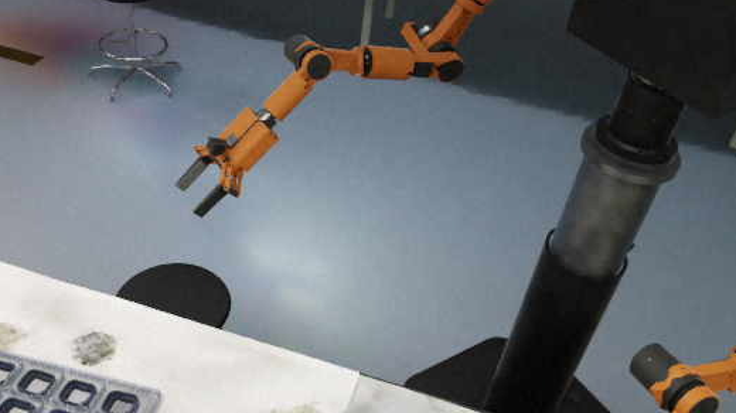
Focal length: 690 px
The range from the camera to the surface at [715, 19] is 0.87 m.
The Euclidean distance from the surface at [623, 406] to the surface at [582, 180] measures 1.35 m.
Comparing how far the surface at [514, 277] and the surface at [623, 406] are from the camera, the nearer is the surface at [623, 406].
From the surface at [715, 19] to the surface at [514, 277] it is 1.84 m.
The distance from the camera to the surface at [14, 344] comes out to 1.22 m.
